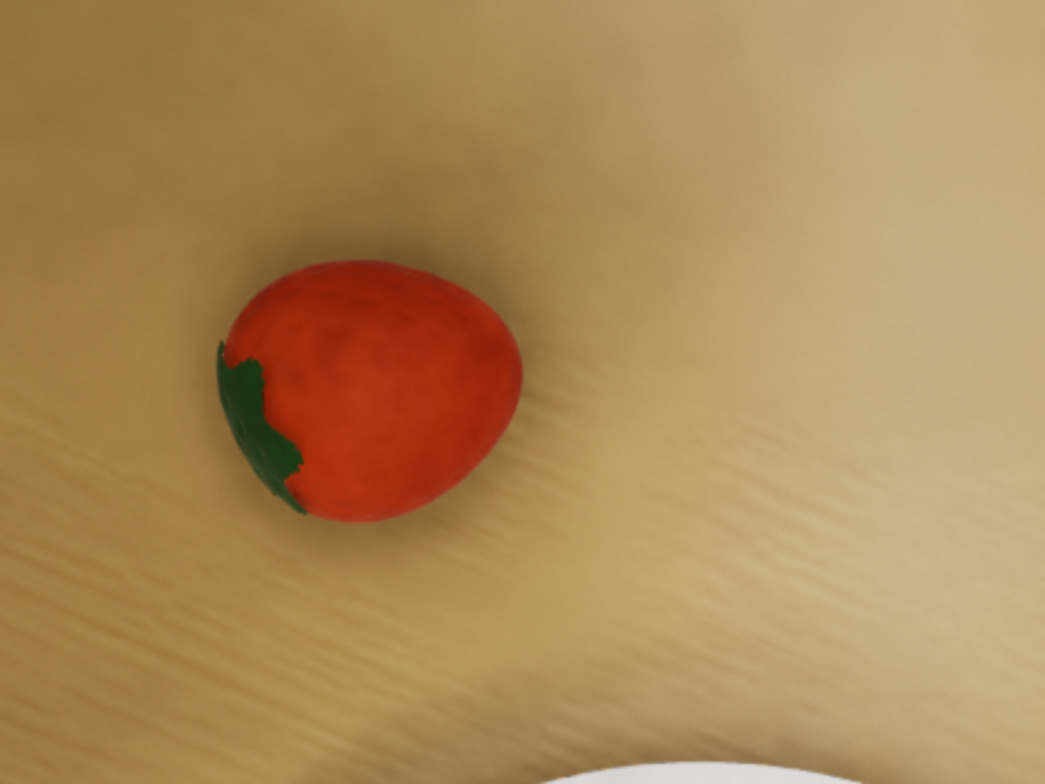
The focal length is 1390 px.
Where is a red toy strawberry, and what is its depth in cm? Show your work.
Position in the image: (418, 383)
Opposite edges: (264, 484), (461, 286)
Size in pixels = √((461 − 264)² + (484 − 286)²) = 279 px
True size ≈ 4.5 cm
Distance from the camera = focal length × true size ÷ size in pixels = 1390 × 4.5 ÷ 279 = 22.4 cm
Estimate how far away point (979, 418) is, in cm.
26.4
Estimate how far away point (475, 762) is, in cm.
26.1
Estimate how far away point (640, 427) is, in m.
0.26
